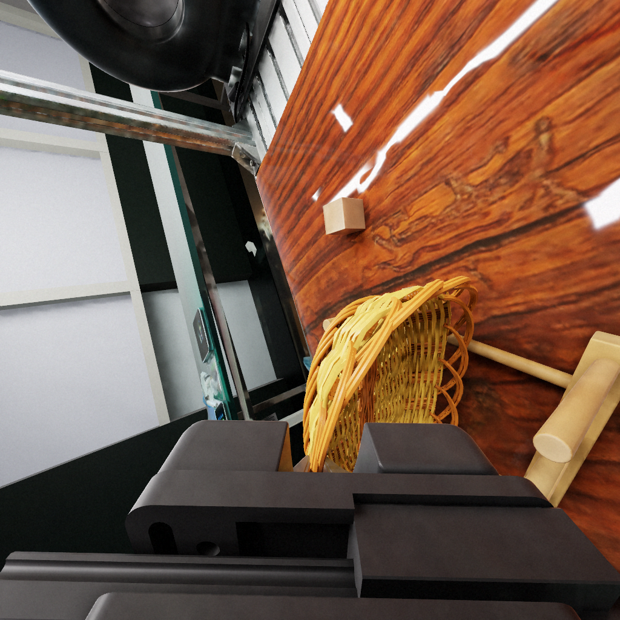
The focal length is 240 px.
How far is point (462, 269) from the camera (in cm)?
18.5
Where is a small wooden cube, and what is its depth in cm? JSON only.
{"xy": [347, 218], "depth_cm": 23.8}
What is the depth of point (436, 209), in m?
0.192
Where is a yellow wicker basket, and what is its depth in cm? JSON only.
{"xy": [349, 367], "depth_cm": 10.1}
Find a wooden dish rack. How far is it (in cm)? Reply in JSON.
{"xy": [572, 430], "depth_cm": 7.9}
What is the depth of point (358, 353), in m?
0.103
